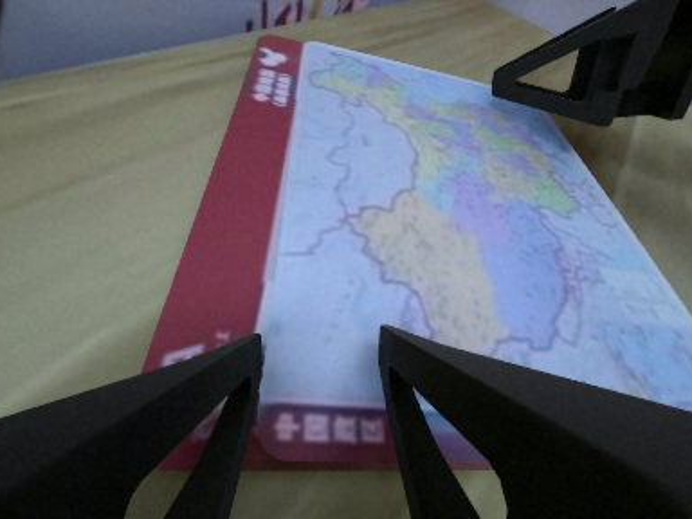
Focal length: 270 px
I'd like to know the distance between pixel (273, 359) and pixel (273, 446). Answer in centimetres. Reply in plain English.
Measured point to point, pixel (273, 359) and pixel (273, 446) are 2.5 cm apart.
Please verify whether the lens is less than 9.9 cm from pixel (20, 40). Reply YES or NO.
NO
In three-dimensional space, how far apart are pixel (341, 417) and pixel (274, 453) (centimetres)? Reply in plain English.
Measured in 3D, the distance from pixel (341, 417) to pixel (274, 453) is 2.3 cm.
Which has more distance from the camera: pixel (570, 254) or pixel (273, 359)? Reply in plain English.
Of pixel (273, 359) and pixel (570, 254), the more distant from the viewpoint is pixel (570, 254).
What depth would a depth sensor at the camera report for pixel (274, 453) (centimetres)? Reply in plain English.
The distance from the camera to pixel (274, 453) is 8.0 cm.
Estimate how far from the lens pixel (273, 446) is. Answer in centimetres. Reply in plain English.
The camera sees pixel (273, 446) at a depth of 8.1 cm.
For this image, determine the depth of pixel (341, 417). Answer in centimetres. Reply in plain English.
From where the picture was taken, pixel (341, 417) is about 9.1 cm away.
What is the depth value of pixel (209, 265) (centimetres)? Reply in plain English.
The z-distance from the camera to pixel (209, 265) is 10.5 cm.
